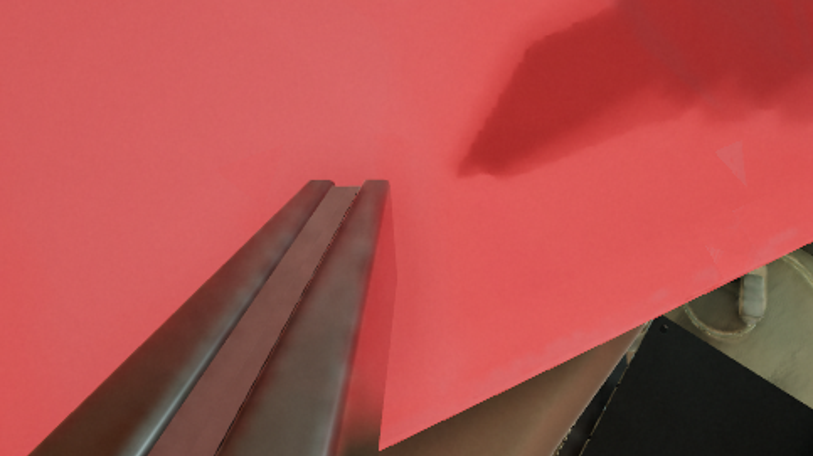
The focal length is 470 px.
(1) Is pixel (527, 371) at a distance of less than 10 centimetres from the tips of the gripper fingers? Return a boolean.
Solution: True
(2) How far ahead of your fingertips is pixel (138, 182), counting only the way the gripper faces? Give it in cm. Roughly is fine. Spell it out.
Solution: Four centimetres
(3) Camera view: pixel (138, 182) left or right of the gripper?
Solution: Left
